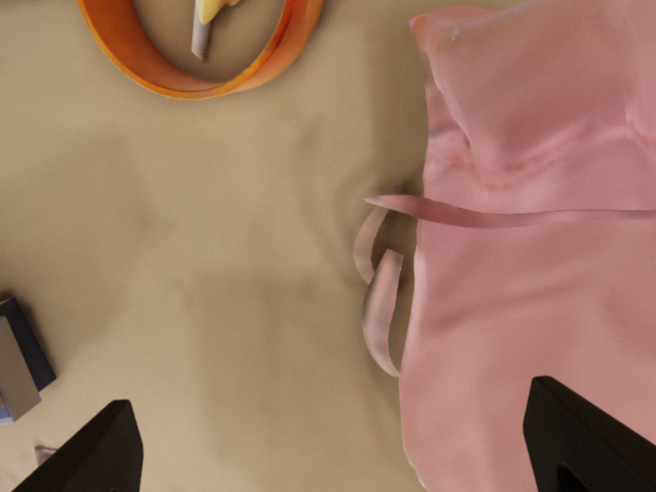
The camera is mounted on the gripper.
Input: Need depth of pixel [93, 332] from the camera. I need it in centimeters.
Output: 20.2 cm from the camera.
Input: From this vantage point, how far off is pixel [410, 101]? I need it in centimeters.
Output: Close to 14.5 cm.
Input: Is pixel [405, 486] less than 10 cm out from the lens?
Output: Nope
